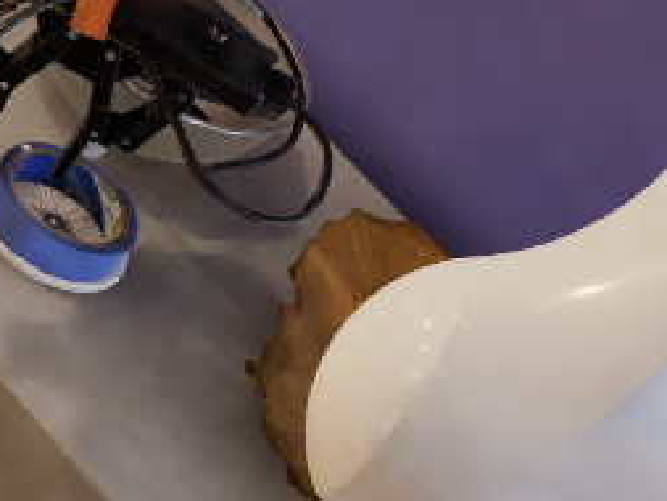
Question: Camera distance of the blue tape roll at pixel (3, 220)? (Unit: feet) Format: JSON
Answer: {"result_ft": 4.6}

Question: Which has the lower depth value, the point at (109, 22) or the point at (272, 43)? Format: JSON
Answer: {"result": "point at (109, 22)"}

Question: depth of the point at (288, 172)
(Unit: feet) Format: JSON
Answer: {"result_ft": 5.4}

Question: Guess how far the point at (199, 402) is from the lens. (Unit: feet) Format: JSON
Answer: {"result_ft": 4.6}

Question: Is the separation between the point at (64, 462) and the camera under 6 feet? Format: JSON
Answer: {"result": true}

